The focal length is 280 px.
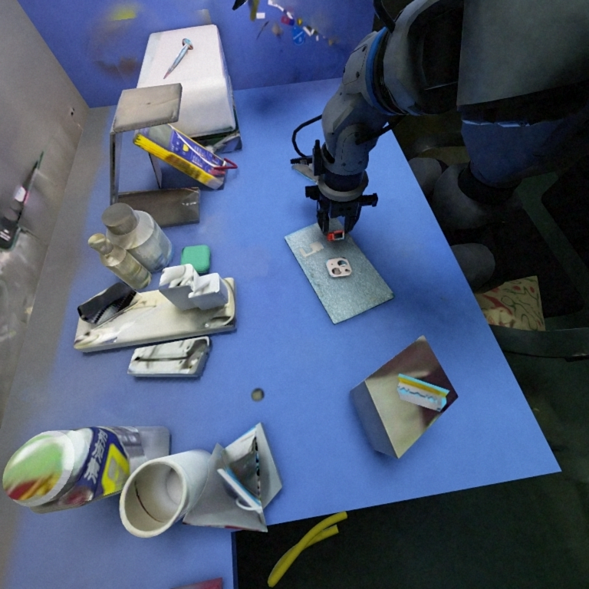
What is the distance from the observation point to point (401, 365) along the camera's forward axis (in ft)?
0.91

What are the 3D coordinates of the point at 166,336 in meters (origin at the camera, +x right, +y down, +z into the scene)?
(-0.178, 0.058, 0.385)

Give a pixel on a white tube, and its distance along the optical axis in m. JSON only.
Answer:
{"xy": [215, 501], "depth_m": 0.277}

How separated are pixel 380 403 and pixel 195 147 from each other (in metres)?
0.51

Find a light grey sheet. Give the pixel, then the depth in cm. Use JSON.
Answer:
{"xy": [351, 294], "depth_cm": 41.9}

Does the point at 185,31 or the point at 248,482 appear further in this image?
the point at 185,31

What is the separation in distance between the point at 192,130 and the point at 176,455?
0.53 meters

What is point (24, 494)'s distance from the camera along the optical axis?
0.618ft

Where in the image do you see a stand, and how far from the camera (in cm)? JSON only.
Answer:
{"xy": [173, 204], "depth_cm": 50.3}

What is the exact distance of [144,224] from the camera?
0.39 m

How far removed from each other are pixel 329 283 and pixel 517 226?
0.83 meters

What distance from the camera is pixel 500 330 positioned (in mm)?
554

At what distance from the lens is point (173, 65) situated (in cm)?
48.2

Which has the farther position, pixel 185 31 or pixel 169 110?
pixel 185 31

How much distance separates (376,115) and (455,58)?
107 millimetres

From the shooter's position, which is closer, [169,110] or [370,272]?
[169,110]

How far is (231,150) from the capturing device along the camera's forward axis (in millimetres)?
569

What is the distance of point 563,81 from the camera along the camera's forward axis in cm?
12.6

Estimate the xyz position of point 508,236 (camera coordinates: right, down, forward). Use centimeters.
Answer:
(67.4, -18.3, 87.3)

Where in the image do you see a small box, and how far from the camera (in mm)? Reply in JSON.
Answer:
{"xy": [383, 403], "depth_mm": 262}

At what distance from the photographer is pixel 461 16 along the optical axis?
0.15m

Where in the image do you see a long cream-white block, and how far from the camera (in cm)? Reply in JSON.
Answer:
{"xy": [207, 308], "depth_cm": 38.7}
